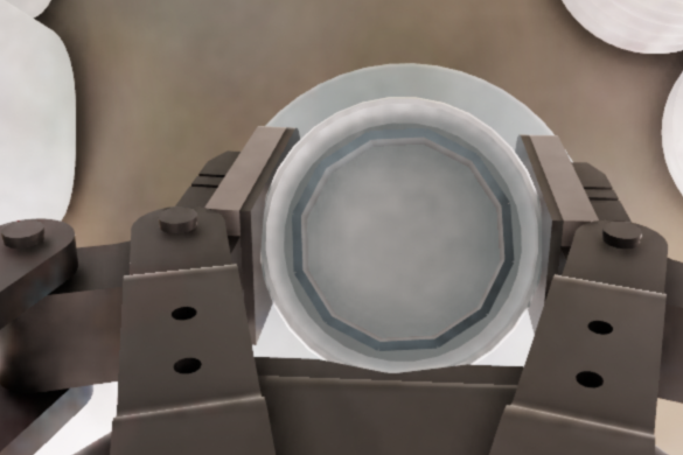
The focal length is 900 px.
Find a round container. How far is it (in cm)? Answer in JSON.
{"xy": [334, 159], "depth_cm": 13.8}
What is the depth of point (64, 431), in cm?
19.9
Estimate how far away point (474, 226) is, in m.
0.144
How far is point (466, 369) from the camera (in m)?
0.094
